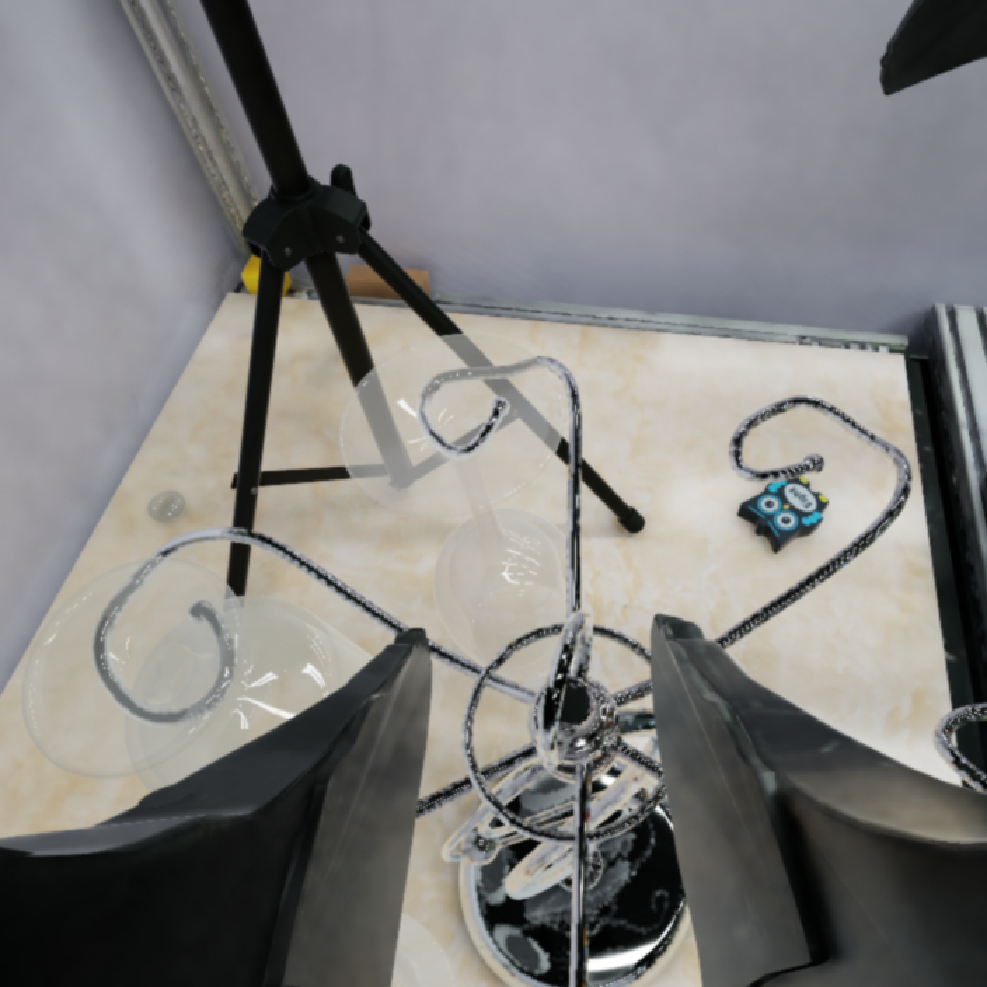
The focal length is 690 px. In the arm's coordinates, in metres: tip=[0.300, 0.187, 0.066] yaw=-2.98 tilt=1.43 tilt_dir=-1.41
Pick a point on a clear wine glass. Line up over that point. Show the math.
Clear wine glass: at (520, 560)
Going straight down, the gripper lands at: (560, 677)
Gap right in the picture ~ -0.016 m
Gap up in the picture ~ 0.082 m
Picture right, in the arm's axes = (cos(yaw), sin(yaw)) = (cos(-2.98), sin(-2.98)) = (-0.987, -0.161)
Picture up, in the arm's axes = (-sin(yaw), cos(yaw)) = (0.161, -0.987)
Move = gap right * picture right + gap up * picture up = -0.016 * (-0.987, -0.161) + 0.082 * (0.161, -0.987) = (0.029, -0.078) m
Goal = tip + move = (0.300, 0.187) + (0.029, -0.078) = (0.329, 0.109) m
Distance to move = sqrt(0.029**2 + (-0.078)**2) = 0.083 m
Lined up before moving (within 0.02 m)? 0.083 >= 0.02, so no
